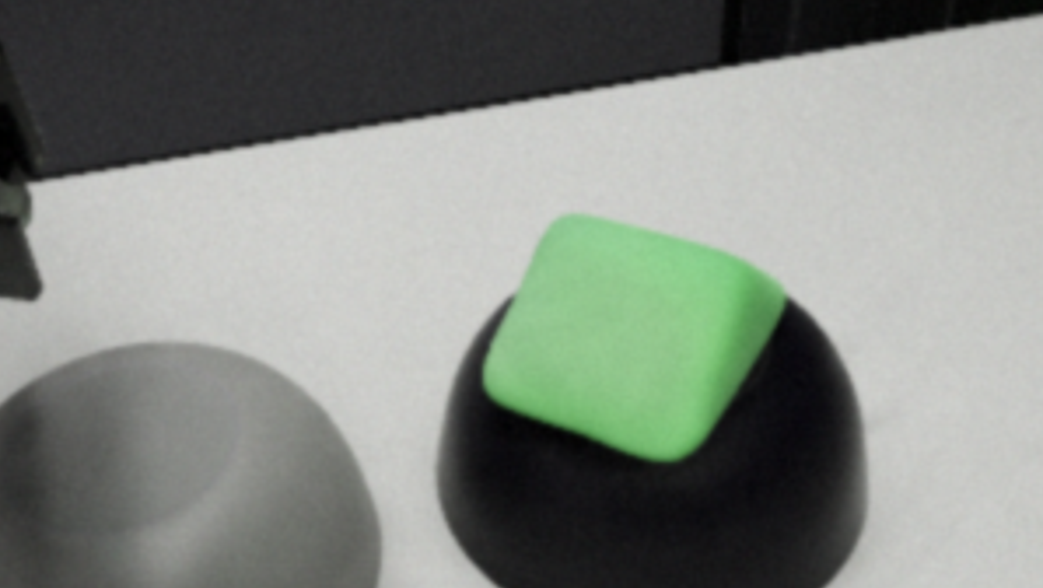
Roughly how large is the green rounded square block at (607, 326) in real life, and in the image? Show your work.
Actual size ~ 8.1 cm
Edge pixels: (518, 294), (745, 377)
Size in pixels = sqrt((745 - 518)**2 + (377 - 294)**2) = 242 px
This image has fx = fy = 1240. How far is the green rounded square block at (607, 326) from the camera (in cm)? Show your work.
Distance from the camera = focal length * actual size / size in pixels = 1240 * 8.1 / 242 = 41.5 cm
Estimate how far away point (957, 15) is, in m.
1.399
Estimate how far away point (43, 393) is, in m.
0.451
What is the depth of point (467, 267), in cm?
60.0
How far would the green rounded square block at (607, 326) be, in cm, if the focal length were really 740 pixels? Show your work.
Distance from the camera = focal length * actual size / size in pixels = 740 * 8.1 / 242 = 24.8 cm
